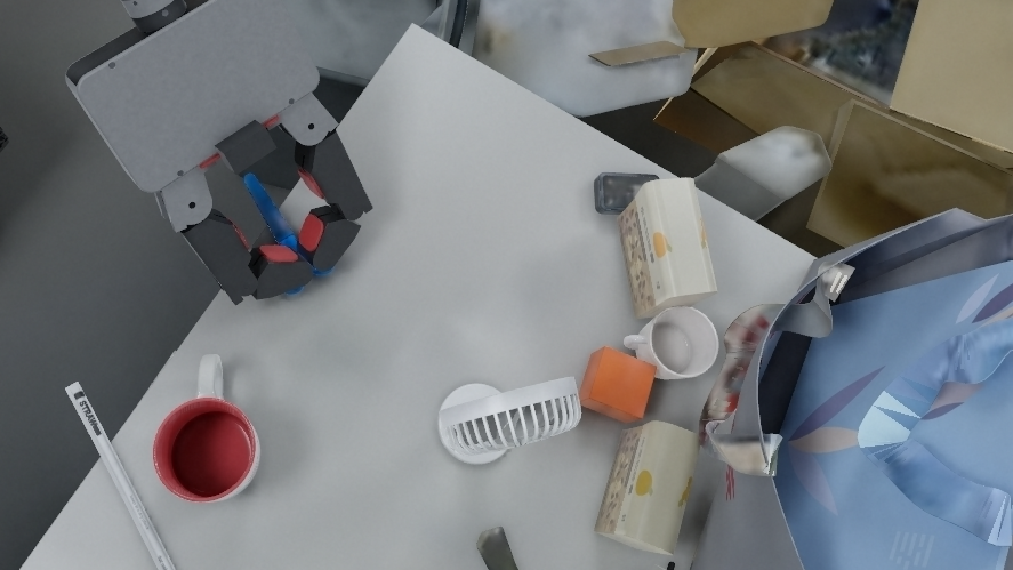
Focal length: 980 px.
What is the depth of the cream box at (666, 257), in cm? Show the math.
Physical span ≈ 11.5 cm
Opposite edges: (650, 181), (676, 305)
Span in the image = √((676 - 650)² + (305 - 181)²) = 127 px
Depth = focal length × physical span / span in the image = 980 × 11.5 / 127 = 88.7 cm
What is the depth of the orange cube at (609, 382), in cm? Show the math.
Physical span ≈ 6.5 cm
Opposite edges: (584, 374), (648, 395)
Span in the image = √((648 - 584)² + (395 - 374)²) = 67 px
Depth = focal length × physical span / span in the image = 980 × 6.5 / 67 = 95.1 cm
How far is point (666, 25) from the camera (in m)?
1.43
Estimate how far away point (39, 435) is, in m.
1.64
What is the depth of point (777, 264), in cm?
99.3
